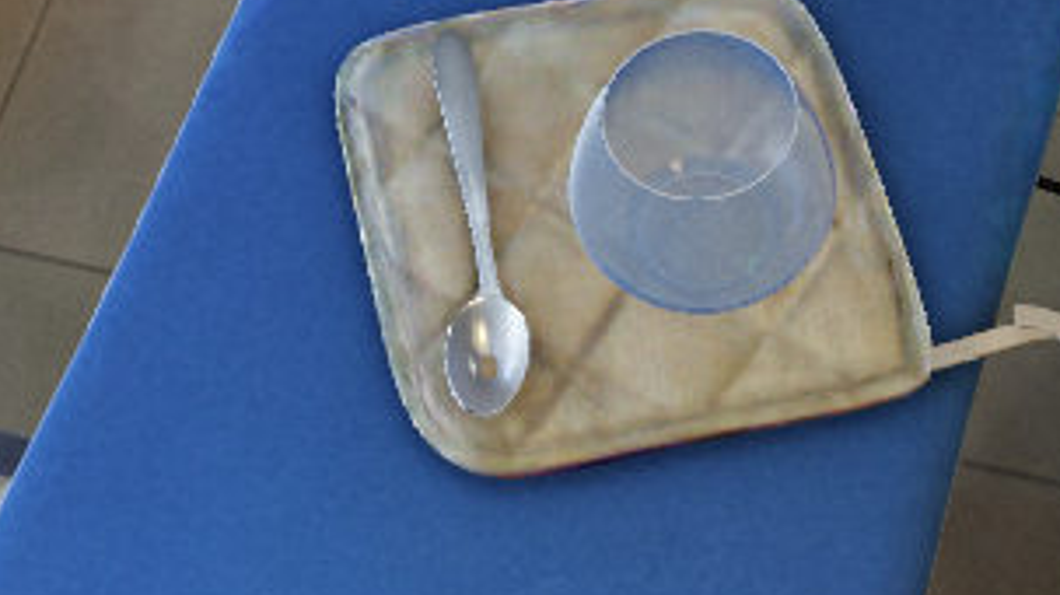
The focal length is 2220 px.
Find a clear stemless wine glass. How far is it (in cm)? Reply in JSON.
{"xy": [725, 180], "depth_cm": 89.6}
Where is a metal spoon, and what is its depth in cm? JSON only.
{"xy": [467, 383], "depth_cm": 88.2}
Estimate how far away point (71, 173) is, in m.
2.025
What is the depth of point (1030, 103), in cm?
89.8
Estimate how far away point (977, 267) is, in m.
0.874
